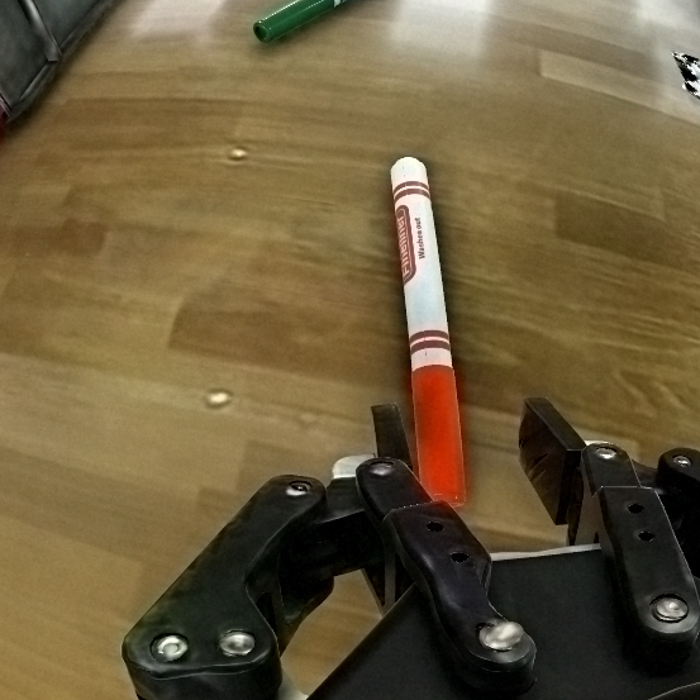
(1) How far away from the viewer does the spot at pixel <342, 699> sit? Use a full sentence.
Solution: From where the picture was taken, the spot at pixel <342, 699> is about 0.065 meters away.
(2) Say the depth of the spot at pixel <214, 31>. Use a full sentence.
Solution: The spot at pixel <214, 31> has a depth from the camera of 0.287 meters.
(3) I want to know how far the spot at pixel <18, 222> is from the camera. Use a full sentence.
Solution: The scene depth at the spot at pixel <18, 222> is 0.235 meters.
(4) Give the depth of the spot at pixel <496, 229> relative to the camera. Use a full sentence.
Solution: The range from the camera to the spot at pixel <496, 229> is 0.225 meters.
(5) Who's closer to the camera, the spot at pixel <263, 533> or the spot at pixel <233, 95>? Use a full sentence.
Solution: Between the spot at pixel <263, 533> and the spot at pixel <233, 95>, the one more in the foreground is the spot at pixel <263, 533>.
